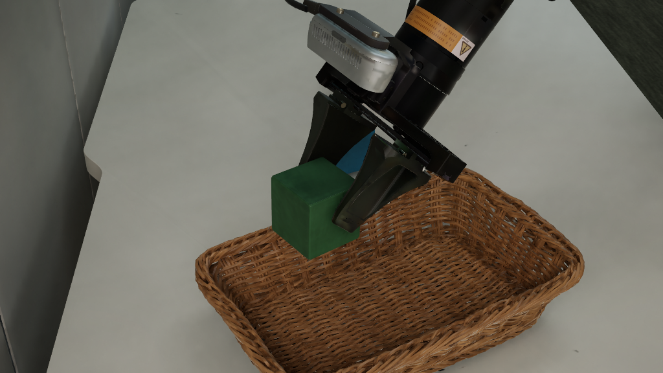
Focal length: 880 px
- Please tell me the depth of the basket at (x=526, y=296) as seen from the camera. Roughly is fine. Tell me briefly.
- Roughly 0.71 meters.
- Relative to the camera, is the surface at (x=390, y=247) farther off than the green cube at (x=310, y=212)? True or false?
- True
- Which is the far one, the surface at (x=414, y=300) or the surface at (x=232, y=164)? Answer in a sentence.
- The surface at (x=232, y=164), it's more distant.
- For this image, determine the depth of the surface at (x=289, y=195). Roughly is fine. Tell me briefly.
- Close to 0.65 meters.
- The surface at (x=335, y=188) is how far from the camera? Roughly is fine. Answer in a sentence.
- It's about 0.65 meters away.
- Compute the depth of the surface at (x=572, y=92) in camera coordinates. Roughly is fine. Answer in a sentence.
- The surface at (x=572, y=92) sits about 1.14 meters away.
